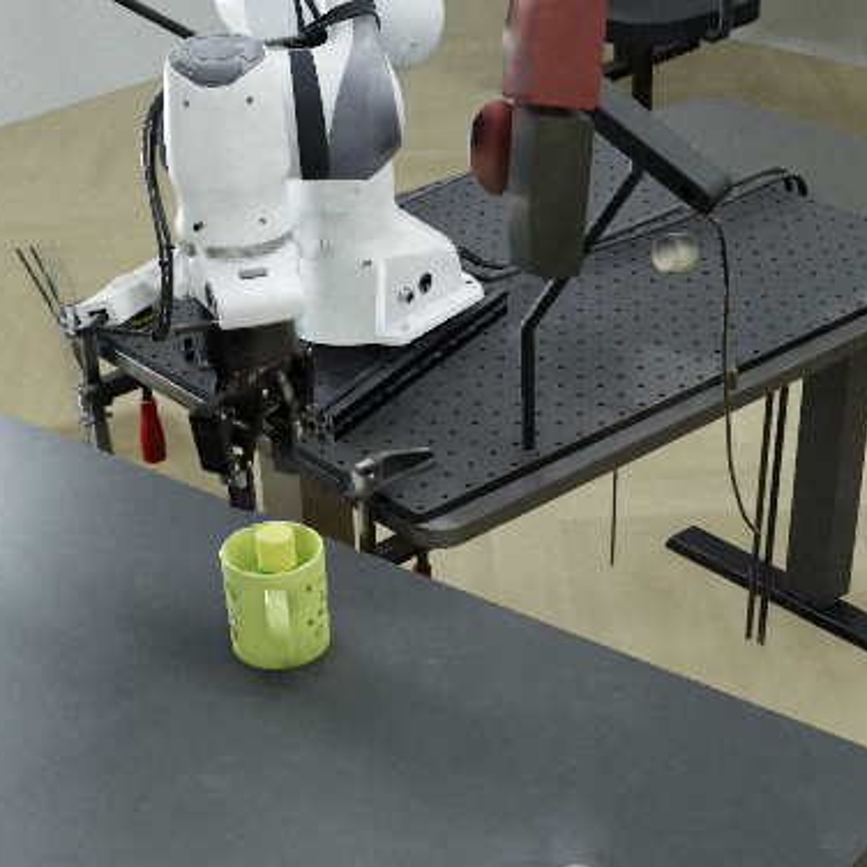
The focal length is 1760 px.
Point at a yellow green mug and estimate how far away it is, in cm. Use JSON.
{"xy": [259, 623], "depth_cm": 145.9}
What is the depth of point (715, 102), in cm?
267.1
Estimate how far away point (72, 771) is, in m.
1.38
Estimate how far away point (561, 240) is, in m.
1.34
